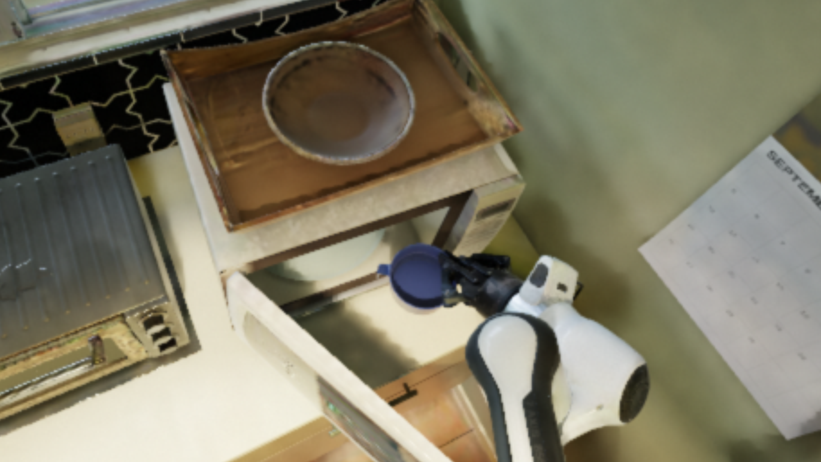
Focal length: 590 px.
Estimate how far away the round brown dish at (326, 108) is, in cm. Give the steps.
True size ~ 25.0 cm
Edge pixels: (262, 103), (414, 103)
Size in pixels = 414 - 262 = 152 px
Distance from the camera = focal length * true size / size in pixels = 590 * 25.0 / 152 = 97.0 cm
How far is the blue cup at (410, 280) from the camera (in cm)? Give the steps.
True size ~ 10.8 cm
Edge pixels: (408, 312), (413, 244)
Size in pixels = sqrt((413 - 408)**2 + (312 - 244)**2) = 68 px
Distance from the camera = focal length * true size / size in pixels = 590 * 10.8 / 68 = 93.7 cm
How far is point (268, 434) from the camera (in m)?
1.021
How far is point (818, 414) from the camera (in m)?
0.742
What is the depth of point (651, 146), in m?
0.873
